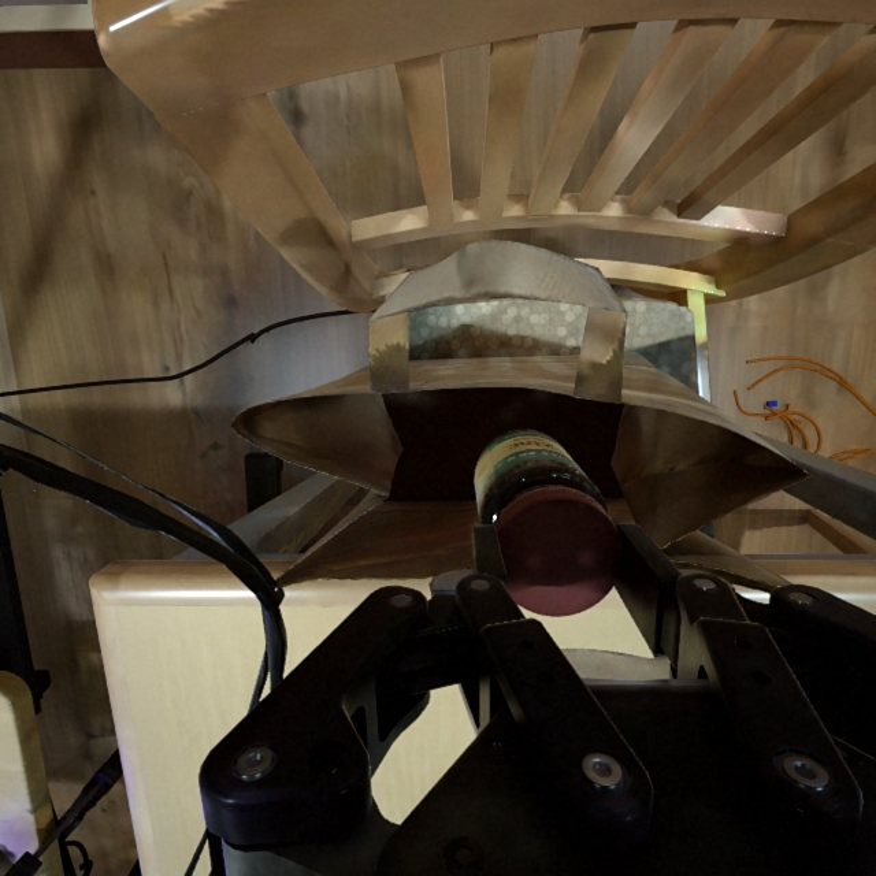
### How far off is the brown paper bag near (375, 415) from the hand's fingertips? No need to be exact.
The distance separating the brown paper bag near (375, 415) from the fingertips is 34 cm.

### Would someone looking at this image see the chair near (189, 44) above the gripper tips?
Yes.

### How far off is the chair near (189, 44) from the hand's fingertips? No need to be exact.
The distance separating the chair near (189, 44) from the fingertips is 24 cm.

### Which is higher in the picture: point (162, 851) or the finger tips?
In the picture, the finger tips appear higher than point (162, 851).

